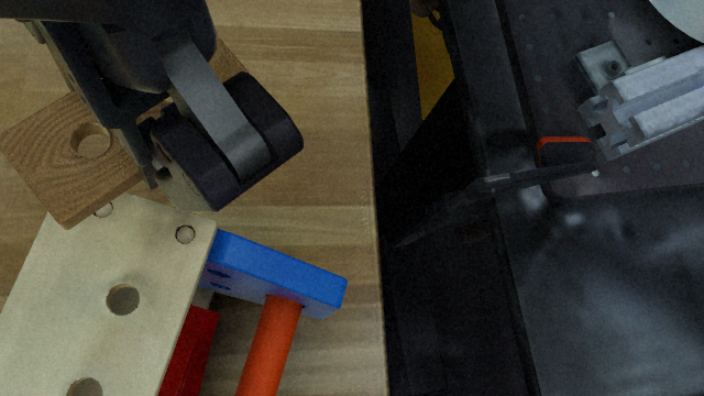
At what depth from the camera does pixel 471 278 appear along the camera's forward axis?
1.232m

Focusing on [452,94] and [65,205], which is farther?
[452,94]

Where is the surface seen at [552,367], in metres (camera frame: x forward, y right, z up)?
(0.409, 0.131, -0.111)

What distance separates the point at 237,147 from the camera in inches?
5.45

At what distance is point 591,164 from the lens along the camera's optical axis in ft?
1.412

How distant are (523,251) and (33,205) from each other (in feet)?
1.047

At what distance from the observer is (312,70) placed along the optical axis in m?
0.450

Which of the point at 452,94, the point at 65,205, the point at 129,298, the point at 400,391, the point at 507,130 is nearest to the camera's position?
the point at 65,205

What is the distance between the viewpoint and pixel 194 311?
37.6 centimetres

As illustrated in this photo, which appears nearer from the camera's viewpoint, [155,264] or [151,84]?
[151,84]

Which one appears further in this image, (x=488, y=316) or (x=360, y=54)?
(x=488, y=316)

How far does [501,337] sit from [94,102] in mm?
1146

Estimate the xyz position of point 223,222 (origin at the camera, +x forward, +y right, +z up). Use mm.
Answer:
(406, -83, -16)

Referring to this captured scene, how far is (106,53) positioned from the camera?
5.35 inches

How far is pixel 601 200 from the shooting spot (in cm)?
45.3

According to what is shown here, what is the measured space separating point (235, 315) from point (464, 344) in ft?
2.871

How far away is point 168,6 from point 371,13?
4.272 ft

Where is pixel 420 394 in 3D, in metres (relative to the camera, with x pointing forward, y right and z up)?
(1.062, 0.117, -0.333)

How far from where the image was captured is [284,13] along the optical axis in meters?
0.459

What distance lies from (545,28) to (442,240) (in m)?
0.801

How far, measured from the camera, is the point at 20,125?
0.728ft

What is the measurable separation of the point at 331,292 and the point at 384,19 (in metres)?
1.147

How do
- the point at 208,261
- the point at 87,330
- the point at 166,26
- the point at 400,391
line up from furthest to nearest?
the point at 400,391, the point at 208,261, the point at 87,330, the point at 166,26
